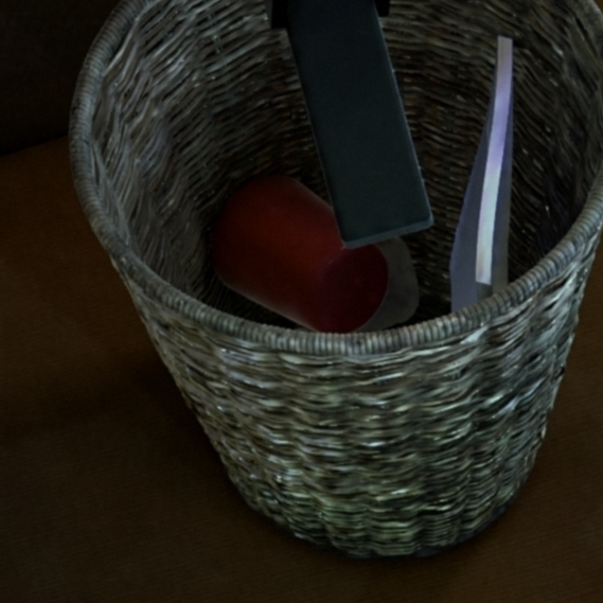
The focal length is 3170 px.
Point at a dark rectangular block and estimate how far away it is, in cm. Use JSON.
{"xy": [380, 163], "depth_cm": 141.6}
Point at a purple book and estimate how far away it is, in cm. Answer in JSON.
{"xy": [491, 202], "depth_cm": 152.7}
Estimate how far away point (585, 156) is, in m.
1.613
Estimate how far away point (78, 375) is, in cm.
180.5
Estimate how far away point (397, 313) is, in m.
1.758
